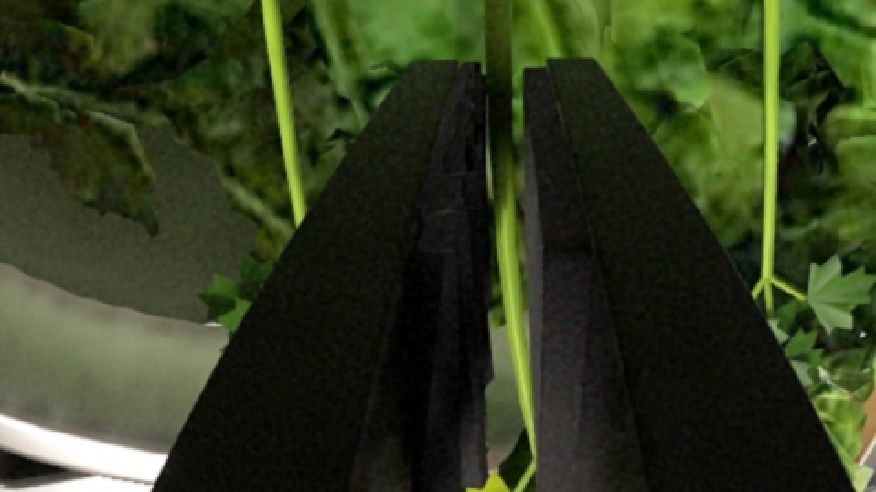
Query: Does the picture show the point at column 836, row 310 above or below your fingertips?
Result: Below
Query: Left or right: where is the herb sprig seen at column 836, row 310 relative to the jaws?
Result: Right
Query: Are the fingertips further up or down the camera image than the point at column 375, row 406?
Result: Up
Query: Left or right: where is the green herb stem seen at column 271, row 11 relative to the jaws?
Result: Left
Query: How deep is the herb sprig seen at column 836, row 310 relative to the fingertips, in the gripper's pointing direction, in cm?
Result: Roughly 1.2 cm
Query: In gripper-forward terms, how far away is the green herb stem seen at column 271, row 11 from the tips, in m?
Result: Roughly 0.023 m
